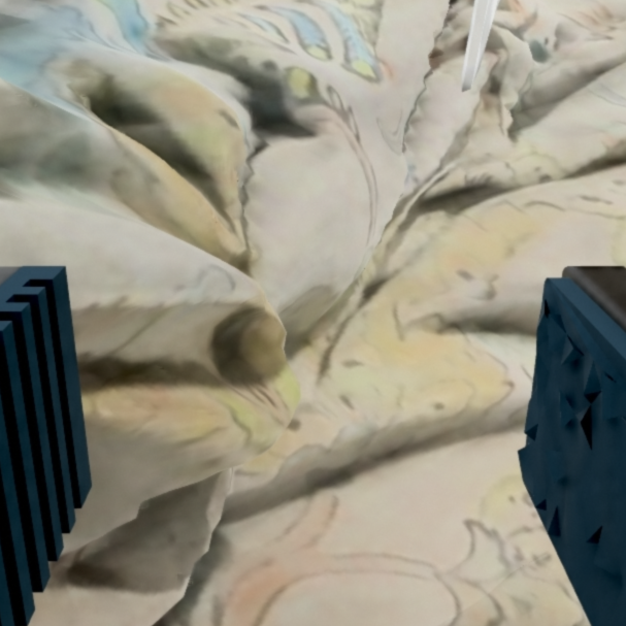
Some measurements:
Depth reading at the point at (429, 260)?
32.1 centimeters
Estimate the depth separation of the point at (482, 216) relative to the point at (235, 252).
13.9 centimeters
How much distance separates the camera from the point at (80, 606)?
18.1 centimeters
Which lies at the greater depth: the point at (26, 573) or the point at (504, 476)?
the point at (504, 476)
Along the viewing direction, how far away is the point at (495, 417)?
26.9 centimeters
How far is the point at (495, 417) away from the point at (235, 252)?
11.9 centimeters
